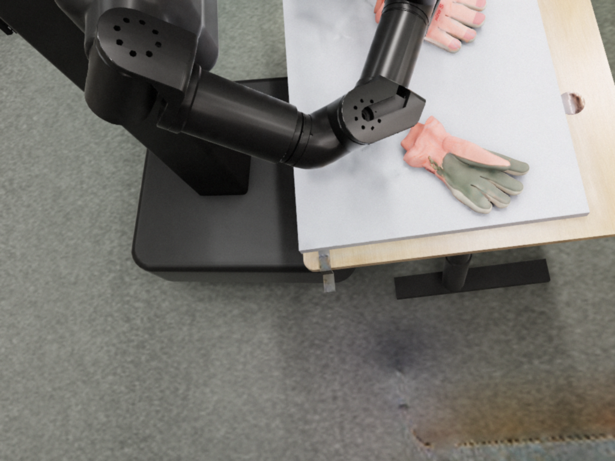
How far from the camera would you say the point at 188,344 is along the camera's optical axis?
5.395 ft

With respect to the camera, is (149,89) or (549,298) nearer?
(149,89)

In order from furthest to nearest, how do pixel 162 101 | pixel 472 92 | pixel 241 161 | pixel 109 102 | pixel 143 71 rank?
pixel 241 161
pixel 472 92
pixel 162 101
pixel 109 102
pixel 143 71

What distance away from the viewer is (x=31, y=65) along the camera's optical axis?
2110 millimetres

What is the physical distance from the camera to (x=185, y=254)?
145.9cm

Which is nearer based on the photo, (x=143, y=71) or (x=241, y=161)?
(x=143, y=71)

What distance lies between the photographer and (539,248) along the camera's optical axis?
152.3 cm

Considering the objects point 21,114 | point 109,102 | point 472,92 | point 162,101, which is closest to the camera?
point 109,102

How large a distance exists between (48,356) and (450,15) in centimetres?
152.4

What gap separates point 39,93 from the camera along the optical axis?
6.756 feet

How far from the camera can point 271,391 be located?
155.3cm

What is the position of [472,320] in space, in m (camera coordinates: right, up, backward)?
(0.455, -0.249, -1.501)

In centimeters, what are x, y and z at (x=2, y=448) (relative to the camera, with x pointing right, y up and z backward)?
(-93.5, -66.8, -166.5)

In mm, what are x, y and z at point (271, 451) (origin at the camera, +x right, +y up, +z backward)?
(-99, -610, -1505)

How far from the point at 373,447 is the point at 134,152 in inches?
48.57

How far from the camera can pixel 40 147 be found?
1.98 meters

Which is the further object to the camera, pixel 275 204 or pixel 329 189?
pixel 275 204

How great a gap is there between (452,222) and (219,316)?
2.998ft

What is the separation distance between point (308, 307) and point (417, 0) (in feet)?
3.25

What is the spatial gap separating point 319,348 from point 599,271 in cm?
79.5

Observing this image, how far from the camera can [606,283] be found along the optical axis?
146.0 cm

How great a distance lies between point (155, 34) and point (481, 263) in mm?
1180

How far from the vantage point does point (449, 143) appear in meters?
0.95
